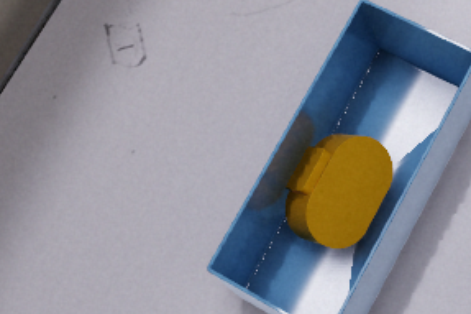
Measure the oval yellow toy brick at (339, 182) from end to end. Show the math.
Physical span: about 6.3 cm
Edge pixels: (308, 241), (364, 136)
Apparent span = sqrt((364 - 308)^2 + (241 - 136)^2) = 119 px
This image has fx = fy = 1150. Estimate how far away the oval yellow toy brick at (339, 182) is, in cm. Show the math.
Distance = focal length * physical span / apparent span = 1150 * 6.3 / 119 = 60.9 cm
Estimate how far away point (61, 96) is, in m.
0.71
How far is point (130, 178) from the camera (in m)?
0.68
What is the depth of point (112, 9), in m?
0.72
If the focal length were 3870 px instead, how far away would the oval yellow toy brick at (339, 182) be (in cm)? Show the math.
Distance = focal length * physical span / apparent span = 3870 * 6.3 / 119 = 204.9 cm
